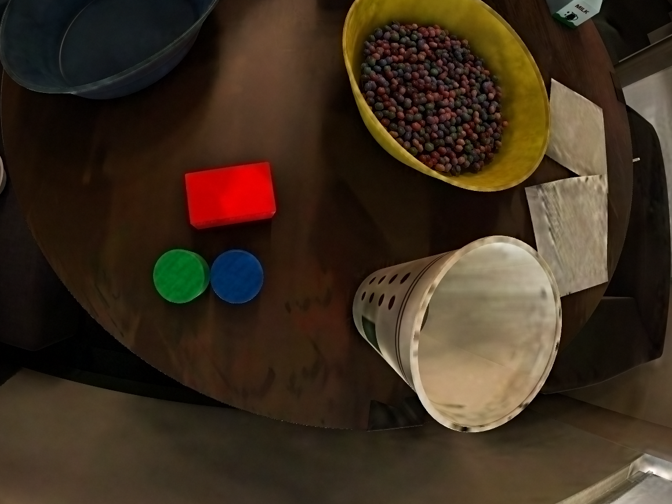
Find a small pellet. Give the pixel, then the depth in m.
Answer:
(379, 47), 0.229 m

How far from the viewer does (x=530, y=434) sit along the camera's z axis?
3.332 feet

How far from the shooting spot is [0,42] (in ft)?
0.415

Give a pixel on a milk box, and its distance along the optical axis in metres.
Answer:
(570,0), 0.300 metres

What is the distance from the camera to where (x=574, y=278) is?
31.2 centimetres

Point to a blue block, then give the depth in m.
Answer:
[228, 270], 0.193 m

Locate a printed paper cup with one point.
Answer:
[464,348]

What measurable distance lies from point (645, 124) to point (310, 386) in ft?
5.015

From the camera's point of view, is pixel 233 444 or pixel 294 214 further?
pixel 233 444

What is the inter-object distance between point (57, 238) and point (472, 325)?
0.291 metres

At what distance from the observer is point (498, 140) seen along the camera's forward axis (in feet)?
0.841

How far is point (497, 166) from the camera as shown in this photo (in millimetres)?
245

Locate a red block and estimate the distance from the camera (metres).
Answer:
(235,197), 0.200 metres

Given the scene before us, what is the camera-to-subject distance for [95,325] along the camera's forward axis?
110.3 cm

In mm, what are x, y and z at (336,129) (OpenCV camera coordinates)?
(0, -91, 251)

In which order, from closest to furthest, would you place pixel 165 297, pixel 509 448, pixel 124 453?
pixel 165 297, pixel 124 453, pixel 509 448

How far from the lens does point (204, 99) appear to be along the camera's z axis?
226 millimetres

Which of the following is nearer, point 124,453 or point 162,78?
point 162,78

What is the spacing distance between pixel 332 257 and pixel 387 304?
0.270 ft

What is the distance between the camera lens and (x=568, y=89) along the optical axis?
32.6 centimetres

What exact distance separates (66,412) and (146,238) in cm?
97.2

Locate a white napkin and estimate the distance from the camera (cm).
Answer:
[577,234], 31.6 cm

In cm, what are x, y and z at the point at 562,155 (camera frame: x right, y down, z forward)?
(24.4, -10.2, 31.4)
